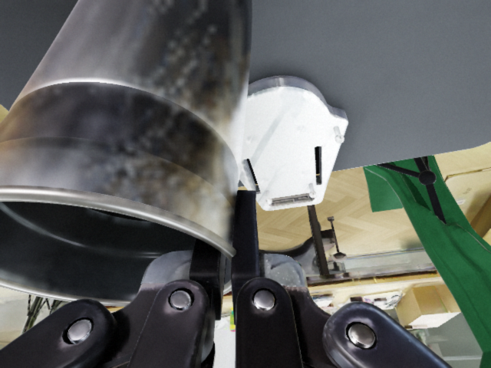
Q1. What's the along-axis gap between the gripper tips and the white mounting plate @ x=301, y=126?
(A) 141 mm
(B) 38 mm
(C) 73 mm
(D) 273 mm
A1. D

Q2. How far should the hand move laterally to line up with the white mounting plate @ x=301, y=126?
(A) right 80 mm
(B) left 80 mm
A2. A

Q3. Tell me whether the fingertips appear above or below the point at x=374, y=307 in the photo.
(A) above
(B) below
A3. A

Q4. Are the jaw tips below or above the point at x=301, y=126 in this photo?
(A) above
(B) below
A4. B

